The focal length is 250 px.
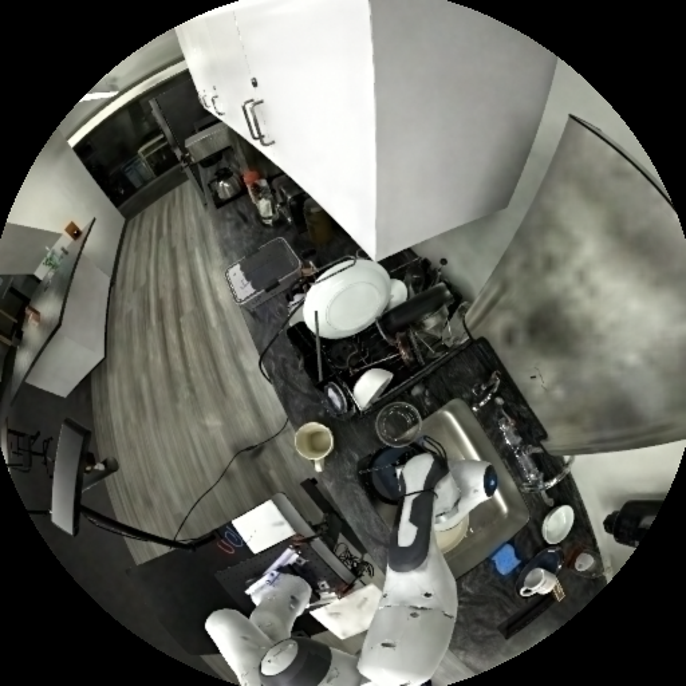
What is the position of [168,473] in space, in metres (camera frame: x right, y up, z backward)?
(-1.376, -1.028, -1.408)

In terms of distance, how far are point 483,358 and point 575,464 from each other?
458mm

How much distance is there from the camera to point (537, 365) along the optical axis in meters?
0.260

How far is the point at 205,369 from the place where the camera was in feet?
5.658

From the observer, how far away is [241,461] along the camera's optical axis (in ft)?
4.720

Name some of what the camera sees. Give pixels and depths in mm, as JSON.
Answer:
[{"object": "clear plastic container", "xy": [253, 278], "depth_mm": 811}, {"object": "wall cupboard door", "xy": [312, 140], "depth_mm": 252}]

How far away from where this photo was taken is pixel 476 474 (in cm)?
38.6

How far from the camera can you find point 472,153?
0.211 m

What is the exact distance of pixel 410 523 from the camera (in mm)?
283

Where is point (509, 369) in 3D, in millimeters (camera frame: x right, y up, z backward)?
(261, -41, -324)

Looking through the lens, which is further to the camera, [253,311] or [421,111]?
[253,311]

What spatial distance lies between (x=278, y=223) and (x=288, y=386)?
0.769m

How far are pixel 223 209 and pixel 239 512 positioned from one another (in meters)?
1.916

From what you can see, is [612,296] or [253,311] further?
[253,311]

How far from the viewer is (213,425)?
1548 millimetres

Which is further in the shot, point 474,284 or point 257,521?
point 257,521

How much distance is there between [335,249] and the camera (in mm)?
928

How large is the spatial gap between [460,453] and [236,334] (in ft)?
5.613
